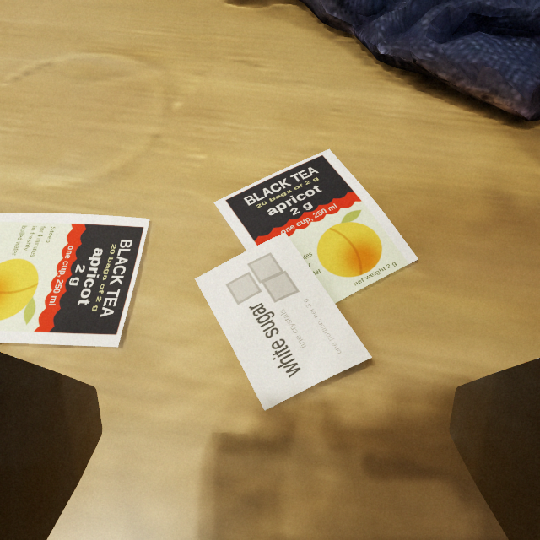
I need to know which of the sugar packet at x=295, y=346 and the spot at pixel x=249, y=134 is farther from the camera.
spot at pixel x=249, y=134
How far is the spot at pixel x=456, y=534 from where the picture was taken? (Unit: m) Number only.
0.135
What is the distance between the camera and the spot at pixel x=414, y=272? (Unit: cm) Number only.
18.1
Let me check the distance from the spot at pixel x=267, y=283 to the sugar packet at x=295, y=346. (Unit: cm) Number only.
2.6
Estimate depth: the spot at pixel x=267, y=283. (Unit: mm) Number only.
173
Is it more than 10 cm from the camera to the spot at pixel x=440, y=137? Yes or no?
Yes.
